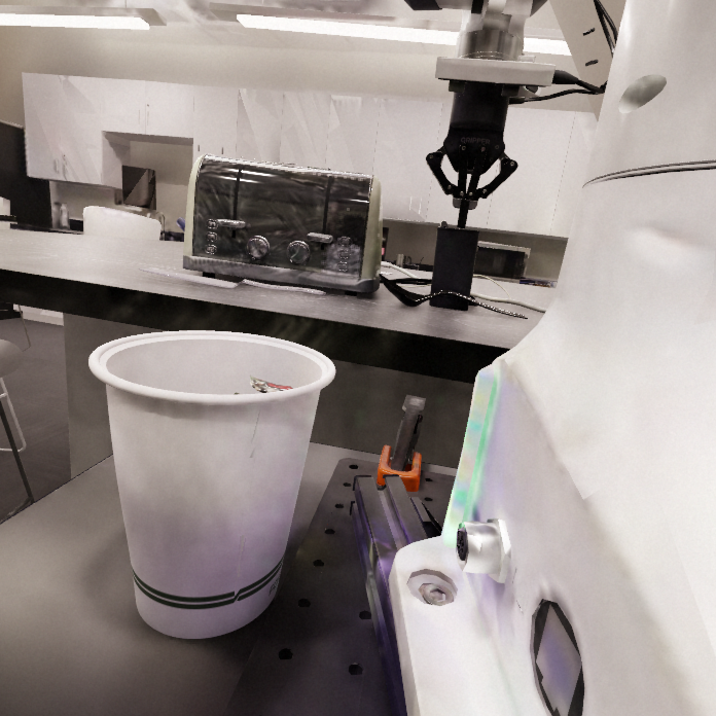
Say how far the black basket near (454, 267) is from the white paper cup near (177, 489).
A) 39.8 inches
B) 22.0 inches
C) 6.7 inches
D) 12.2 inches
B

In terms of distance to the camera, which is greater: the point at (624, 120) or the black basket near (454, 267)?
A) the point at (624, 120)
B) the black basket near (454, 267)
B

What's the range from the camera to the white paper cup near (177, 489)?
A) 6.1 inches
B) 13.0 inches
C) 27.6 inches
A

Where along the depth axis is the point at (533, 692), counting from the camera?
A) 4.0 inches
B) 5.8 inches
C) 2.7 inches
A

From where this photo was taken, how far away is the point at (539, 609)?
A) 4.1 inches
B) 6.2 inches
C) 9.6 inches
A

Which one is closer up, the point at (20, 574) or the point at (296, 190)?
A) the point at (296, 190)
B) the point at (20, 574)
B

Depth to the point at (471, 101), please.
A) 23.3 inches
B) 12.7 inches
A

